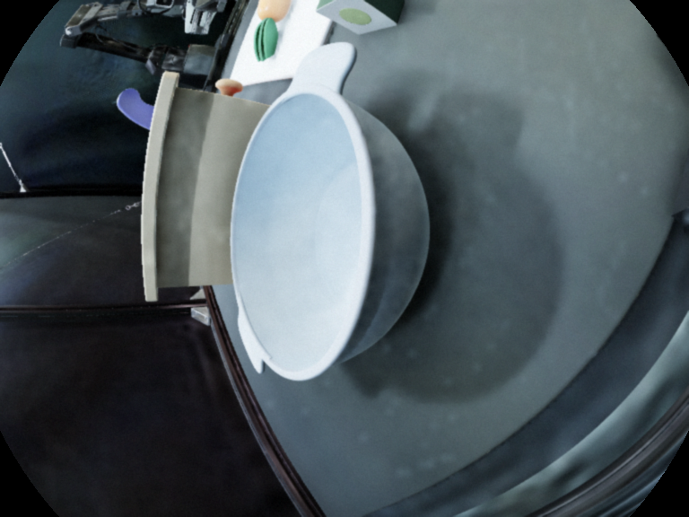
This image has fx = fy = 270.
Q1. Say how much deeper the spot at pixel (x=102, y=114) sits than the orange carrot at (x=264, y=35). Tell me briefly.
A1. Around 30.2 centimetres, I think.

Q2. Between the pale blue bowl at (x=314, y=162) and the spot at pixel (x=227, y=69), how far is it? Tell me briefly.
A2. 56.4 centimetres or so.

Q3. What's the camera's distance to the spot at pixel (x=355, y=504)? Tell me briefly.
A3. The depth is 14.3 centimetres.

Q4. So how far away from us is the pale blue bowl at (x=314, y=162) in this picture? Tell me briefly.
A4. 14.8 centimetres, roughly.

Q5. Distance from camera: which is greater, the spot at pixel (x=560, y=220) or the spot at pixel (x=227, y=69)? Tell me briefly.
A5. The spot at pixel (x=227, y=69) is more distant.

